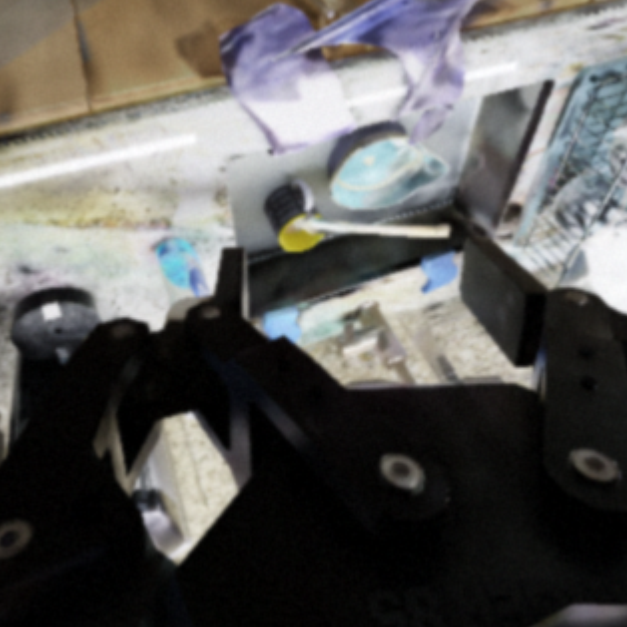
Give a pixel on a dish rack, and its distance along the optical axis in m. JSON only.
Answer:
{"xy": [594, 106], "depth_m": 0.806}

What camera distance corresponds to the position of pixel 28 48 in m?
0.652

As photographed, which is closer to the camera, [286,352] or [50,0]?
[286,352]

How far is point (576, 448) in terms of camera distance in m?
0.080

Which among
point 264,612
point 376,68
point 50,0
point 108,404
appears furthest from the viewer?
point 50,0

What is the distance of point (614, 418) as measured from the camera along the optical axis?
0.276 ft

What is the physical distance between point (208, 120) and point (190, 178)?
86mm

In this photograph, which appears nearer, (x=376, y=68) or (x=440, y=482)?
(x=440, y=482)

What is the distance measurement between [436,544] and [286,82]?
56.6 centimetres

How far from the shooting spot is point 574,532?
7.5cm

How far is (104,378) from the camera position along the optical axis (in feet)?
0.303

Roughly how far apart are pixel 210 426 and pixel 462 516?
55 mm

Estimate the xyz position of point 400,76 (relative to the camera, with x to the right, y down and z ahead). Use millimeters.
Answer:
(106, -307, 607)

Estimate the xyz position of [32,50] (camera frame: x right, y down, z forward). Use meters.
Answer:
(-0.426, -0.396, 0.648)

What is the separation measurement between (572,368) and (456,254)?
95.0 centimetres

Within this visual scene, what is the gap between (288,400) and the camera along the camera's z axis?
84 mm

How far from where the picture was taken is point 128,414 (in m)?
0.108

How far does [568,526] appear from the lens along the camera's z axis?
7.6 cm
